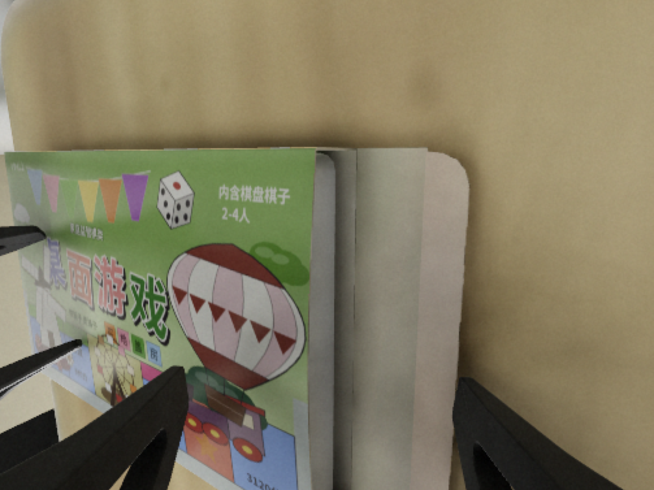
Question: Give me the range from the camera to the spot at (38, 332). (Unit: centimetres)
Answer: About 20.7 centimetres.

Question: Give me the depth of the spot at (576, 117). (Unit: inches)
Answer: About 3.4 inches.

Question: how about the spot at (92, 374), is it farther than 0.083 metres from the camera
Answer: Yes.

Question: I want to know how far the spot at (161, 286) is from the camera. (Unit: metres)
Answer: About 0.135 metres.

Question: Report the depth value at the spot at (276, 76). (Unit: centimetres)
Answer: About 12.5 centimetres.

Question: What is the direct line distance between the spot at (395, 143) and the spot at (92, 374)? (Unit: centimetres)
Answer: About 16.6 centimetres.

